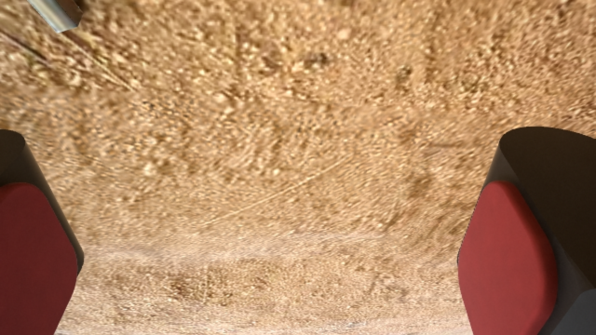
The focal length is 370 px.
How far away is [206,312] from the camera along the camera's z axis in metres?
0.583

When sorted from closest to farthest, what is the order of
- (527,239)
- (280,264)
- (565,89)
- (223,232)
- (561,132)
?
(527,239) < (561,132) < (565,89) < (223,232) < (280,264)

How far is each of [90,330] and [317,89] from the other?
1.866 ft

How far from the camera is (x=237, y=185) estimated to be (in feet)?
0.977

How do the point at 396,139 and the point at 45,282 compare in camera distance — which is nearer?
the point at 45,282

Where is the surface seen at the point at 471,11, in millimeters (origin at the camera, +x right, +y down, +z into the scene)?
(93, -84, 198)

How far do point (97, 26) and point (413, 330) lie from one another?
877 millimetres

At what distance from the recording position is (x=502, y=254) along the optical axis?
0.233 ft

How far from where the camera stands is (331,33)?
200mm

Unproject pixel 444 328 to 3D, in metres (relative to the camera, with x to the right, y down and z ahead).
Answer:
(0.341, 0.376, 0.858)

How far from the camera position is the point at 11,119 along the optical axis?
222 millimetres

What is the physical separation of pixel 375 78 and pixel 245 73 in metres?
0.080

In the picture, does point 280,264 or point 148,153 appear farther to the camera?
point 280,264

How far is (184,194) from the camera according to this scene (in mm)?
300

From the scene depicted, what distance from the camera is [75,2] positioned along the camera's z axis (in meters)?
0.173

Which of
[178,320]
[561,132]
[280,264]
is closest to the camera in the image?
[561,132]

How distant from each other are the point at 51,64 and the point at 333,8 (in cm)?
15.2

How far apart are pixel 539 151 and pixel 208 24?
16.3 centimetres

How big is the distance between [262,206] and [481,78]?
0.644 ft

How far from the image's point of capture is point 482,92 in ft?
0.811

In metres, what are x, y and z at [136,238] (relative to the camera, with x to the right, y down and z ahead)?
(-0.153, 0.067, 0.349)

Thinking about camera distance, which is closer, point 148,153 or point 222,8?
point 222,8

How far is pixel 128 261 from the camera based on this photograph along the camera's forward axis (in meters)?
0.423
